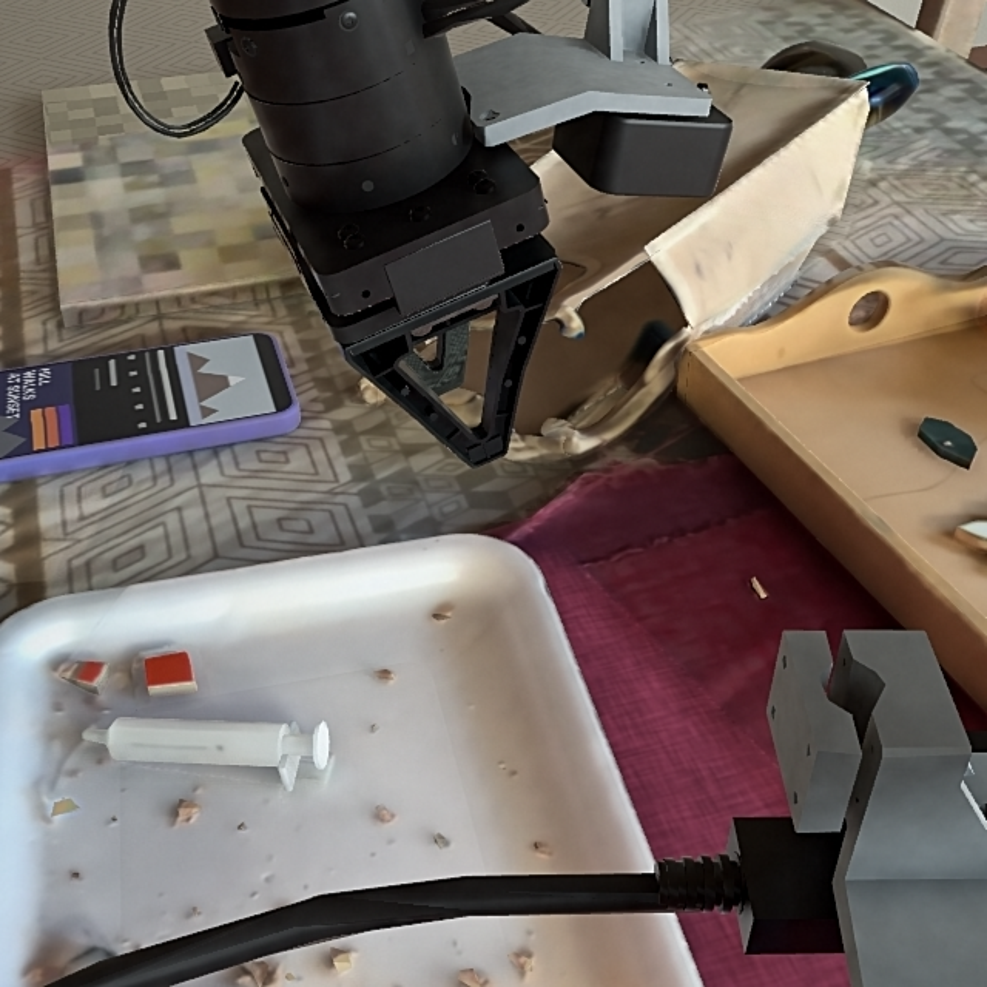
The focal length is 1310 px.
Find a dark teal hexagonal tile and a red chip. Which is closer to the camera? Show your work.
Dark teal hexagonal tile: at (949, 435), depth ≈ 56.2 cm
Red chip: at (80, 676), depth ≈ 44.9 cm
Compare the depths: 44.9 < 56.2
Closer to the camera: red chip
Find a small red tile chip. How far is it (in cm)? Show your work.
Position in the image: (167, 673)
Opposite edges: (146, 679), (192, 671)
Size in the image = √((192 - 146)² + (679 - 671)²) = 47 px
Actual size ≈ 1.5 cm
Depth = focal length · actual size / size in the image = 1310 · 1.5 / 47 = 41.8 cm
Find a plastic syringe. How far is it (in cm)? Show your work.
Position in the image: (239, 744)
Opposite edges: (109, 752), (328, 756)
Size in the image = √((328 - 109)² + (756 - 752)²) = 219 px
Actual size ≈ 7.1 cm
Depth = focal length · actual size / size in the image = 1310 · 7.1 / 219 = 42.5 cm
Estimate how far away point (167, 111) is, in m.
0.844
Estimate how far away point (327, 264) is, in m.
0.343
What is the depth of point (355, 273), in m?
0.341
